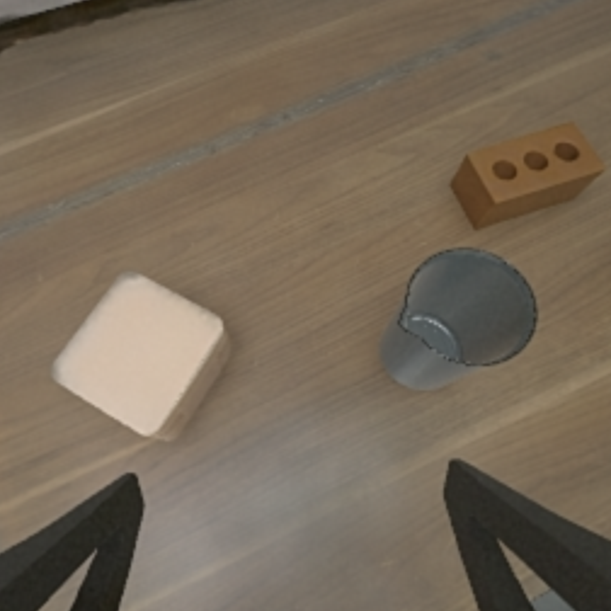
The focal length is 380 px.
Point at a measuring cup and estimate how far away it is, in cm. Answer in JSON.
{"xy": [447, 313], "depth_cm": 30.7}
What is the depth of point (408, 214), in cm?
35.5
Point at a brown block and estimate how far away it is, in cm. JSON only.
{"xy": [505, 183], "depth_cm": 31.6}
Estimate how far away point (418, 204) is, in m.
0.357
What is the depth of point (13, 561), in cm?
6.9
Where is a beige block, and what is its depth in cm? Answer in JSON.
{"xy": [139, 350], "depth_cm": 26.9}
